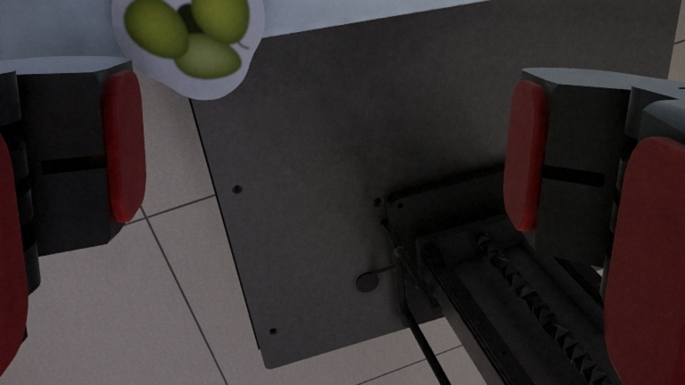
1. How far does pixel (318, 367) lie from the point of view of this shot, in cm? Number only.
135.4
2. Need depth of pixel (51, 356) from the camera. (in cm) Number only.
114.5
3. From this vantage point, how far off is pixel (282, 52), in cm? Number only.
55.3
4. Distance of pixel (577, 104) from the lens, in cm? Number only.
12.7
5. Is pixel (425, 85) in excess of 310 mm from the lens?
yes
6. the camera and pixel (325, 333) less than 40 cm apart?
no
